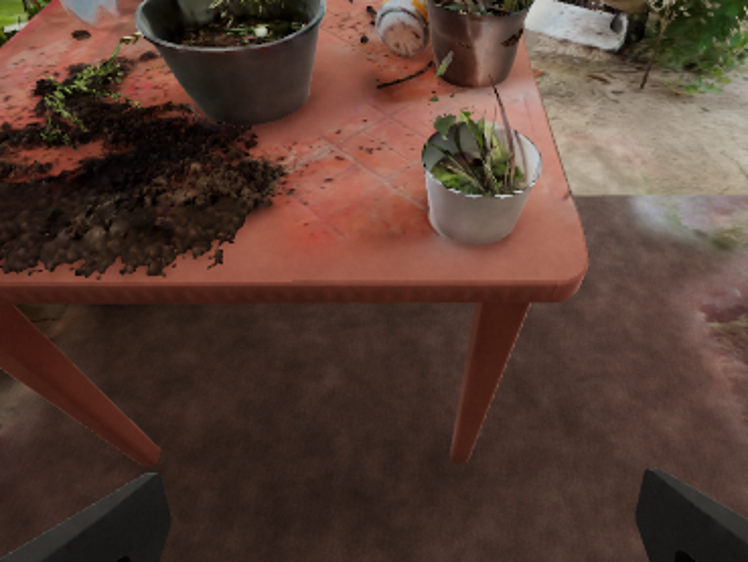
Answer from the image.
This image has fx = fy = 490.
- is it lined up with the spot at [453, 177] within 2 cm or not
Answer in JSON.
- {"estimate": false}
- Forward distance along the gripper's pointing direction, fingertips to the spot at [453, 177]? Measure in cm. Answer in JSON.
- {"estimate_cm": 43.3}
